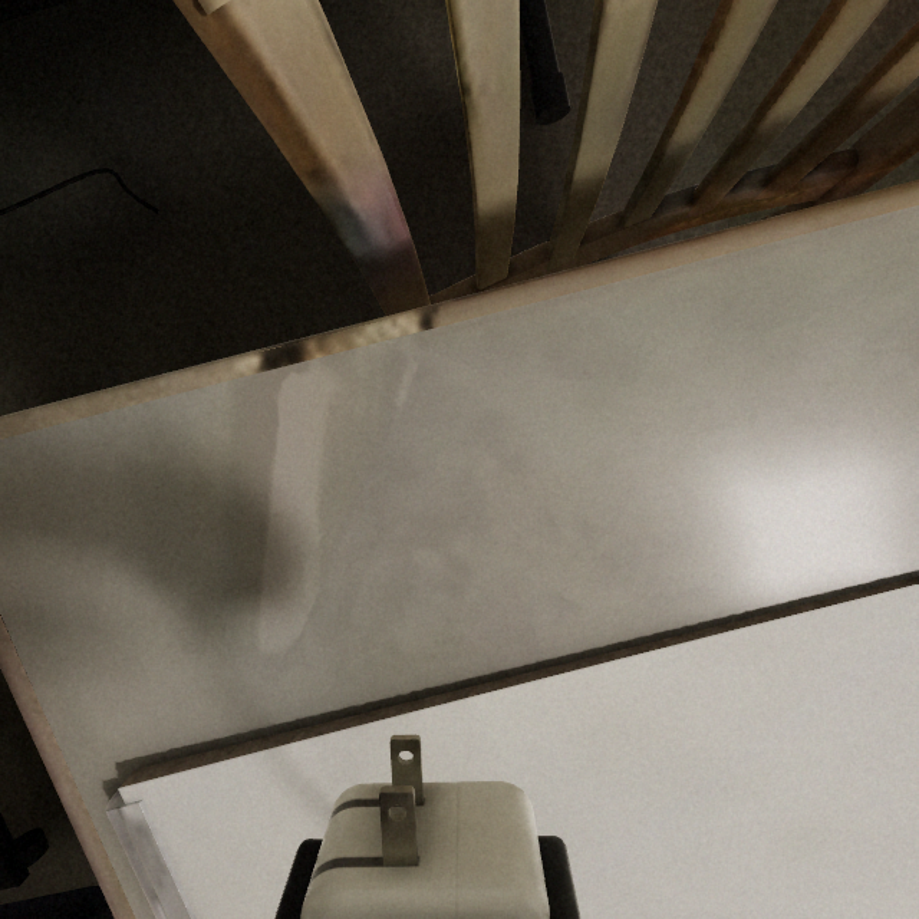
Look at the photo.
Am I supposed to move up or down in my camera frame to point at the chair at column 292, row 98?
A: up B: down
A
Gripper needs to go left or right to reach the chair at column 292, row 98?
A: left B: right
A
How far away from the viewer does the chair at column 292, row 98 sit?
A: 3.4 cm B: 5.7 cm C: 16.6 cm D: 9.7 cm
C
